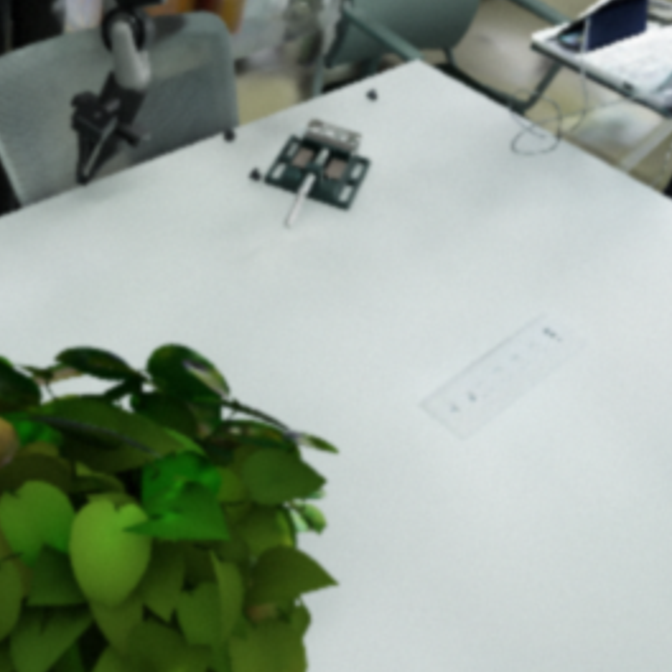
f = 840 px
Of the spot at pixel (x=128, y=418) and the bench vise at (x=309, y=176), the one in front from the camera's view is the spot at pixel (x=128, y=418).
The depth at the flat white strip at (x=533, y=362) is 113.5 cm.
The distance from the camera to the green potted plant at (x=70, y=515) is 50.2 cm.
